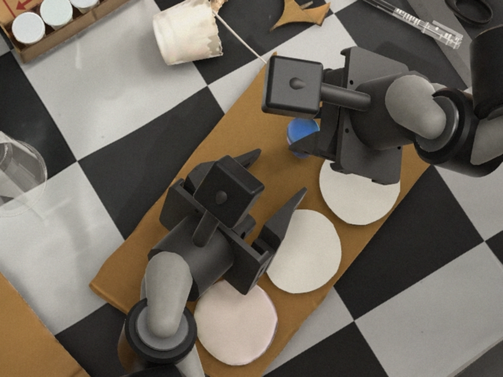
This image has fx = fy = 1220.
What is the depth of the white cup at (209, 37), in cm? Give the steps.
True size ≈ 5.3 cm
Edges: (209, 1), (209, 57)
Size in the image = 57 − 1 = 56 px
Depth = focal length × true size / size in the image = 1220 × 5.3 / 56 = 115.5 cm
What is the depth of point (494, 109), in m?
0.850
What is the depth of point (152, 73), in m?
1.138
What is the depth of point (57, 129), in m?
1.130
